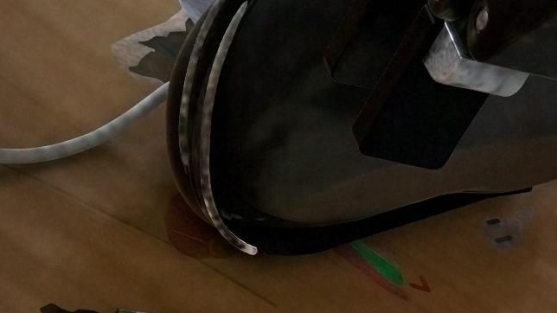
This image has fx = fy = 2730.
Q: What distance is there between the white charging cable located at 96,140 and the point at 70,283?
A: 5.2 centimetres.
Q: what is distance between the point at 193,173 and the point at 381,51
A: 6.9 centimetres.
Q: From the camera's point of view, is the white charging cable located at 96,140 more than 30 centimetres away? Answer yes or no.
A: Yes.
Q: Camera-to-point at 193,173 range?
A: 63.7 centimetres.
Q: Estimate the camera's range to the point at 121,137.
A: 67.0 centimetres.
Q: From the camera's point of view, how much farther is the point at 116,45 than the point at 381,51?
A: 11.1 centimetres.
